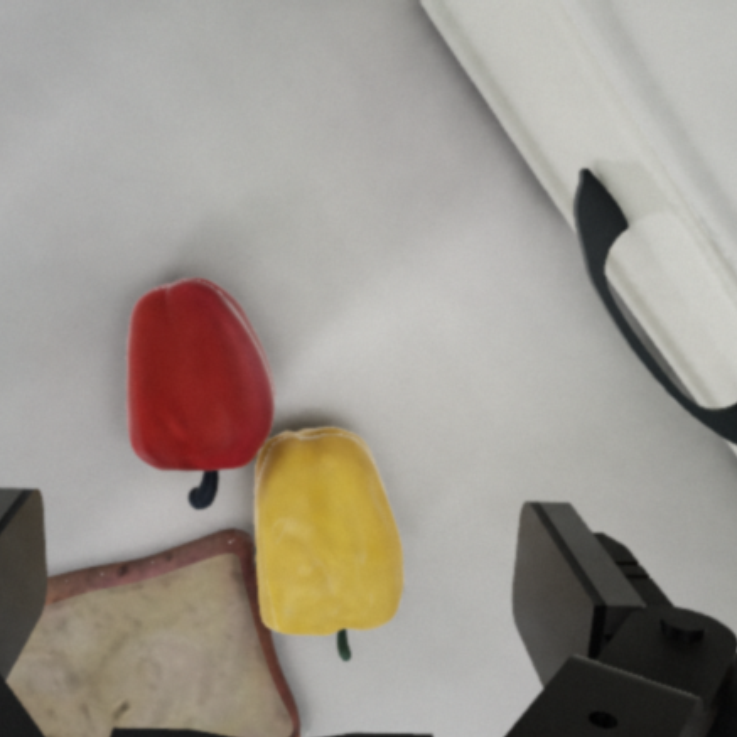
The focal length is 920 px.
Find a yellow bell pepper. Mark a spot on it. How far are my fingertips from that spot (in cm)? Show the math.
Where the fingertips would meet: pixel (282, 540), depth ≈ 15.4 cm
Yellow bell pepper: pixel (341, 498), depth ≈ 37.8 cm
Ahead = object depth − fingertip depth = 37.8 − 15.4 = 22.4 cm
Right of the fingertips ≈ 1.8 cm
Down from the fingertips ≈ 1.6 cm
Total distance = √(ahead² + right² + down²) = √(22.4² + 1.8² + 1.6²) = 22.5 cm
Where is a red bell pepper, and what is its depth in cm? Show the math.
Position in the image: (223, 395)
Edge pixels: (201, 278), (201, 508)
Size in pixels = 508 − 278 = 230 px
Real size ≈ 9.7 cm
Depth = focal length × real size ÷ size in pixels = 920 × 9.7 ÷ 230 = 38.8 cm
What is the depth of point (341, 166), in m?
0.393
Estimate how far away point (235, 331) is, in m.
0.363
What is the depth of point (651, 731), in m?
0.079
